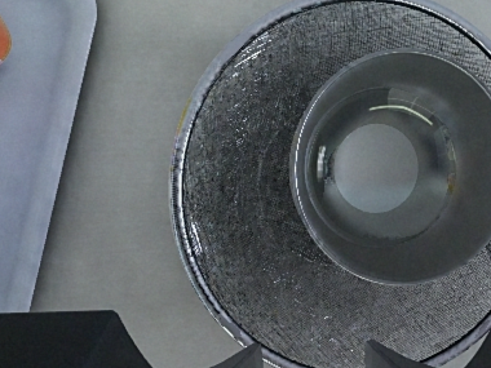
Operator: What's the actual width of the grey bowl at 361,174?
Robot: Just about 13.5 cm.
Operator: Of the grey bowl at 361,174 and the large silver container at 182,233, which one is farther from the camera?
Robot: Farther: the grey bowl
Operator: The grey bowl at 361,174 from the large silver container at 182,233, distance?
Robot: About 12.0 cm.
